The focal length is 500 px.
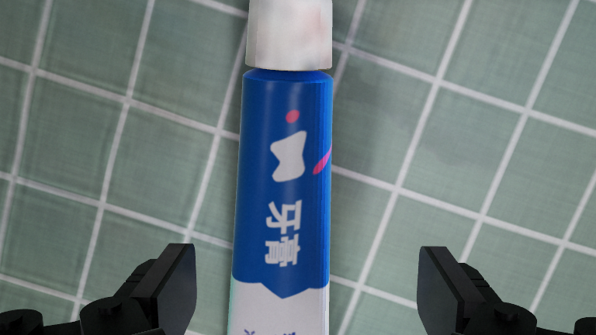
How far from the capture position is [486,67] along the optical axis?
19.7 centimetres

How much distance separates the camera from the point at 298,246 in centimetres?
19.0

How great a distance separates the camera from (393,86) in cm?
19.9

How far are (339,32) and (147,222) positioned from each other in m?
0.114

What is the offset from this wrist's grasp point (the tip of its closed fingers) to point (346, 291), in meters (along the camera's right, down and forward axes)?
(0.019, 0.022, 0.068)

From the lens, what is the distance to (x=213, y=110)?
0.202m

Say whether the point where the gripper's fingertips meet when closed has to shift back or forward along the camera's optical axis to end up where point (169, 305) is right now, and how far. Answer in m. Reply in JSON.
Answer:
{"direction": "back", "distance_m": 0.028}

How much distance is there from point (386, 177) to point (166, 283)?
11.3 cm

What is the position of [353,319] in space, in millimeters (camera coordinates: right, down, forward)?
(25, 68, 223)

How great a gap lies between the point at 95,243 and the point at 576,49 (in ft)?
0.703

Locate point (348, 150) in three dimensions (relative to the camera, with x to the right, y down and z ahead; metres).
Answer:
(0.021, -0.007, 0.205)

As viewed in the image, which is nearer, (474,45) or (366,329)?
(474,45)

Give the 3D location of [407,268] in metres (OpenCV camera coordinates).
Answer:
(0.048, 0.044, 0.217)

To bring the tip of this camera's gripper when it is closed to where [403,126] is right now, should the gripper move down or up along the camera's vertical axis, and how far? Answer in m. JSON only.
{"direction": "up", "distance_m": 0.049}

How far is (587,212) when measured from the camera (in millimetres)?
210

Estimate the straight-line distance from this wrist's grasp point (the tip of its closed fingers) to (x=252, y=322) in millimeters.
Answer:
66

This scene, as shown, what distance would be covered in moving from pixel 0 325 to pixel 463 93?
172 millimetres

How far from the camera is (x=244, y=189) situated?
186 millimetres

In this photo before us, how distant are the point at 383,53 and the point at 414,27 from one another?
0.050ft

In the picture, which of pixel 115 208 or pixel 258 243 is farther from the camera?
pixel 115 208

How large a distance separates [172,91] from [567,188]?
0.168 metres

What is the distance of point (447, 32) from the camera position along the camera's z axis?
0.194 m

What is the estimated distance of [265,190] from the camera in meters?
0.181

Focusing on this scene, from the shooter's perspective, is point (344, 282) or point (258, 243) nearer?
point (258, 243)

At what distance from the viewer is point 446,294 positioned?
121 millimetres
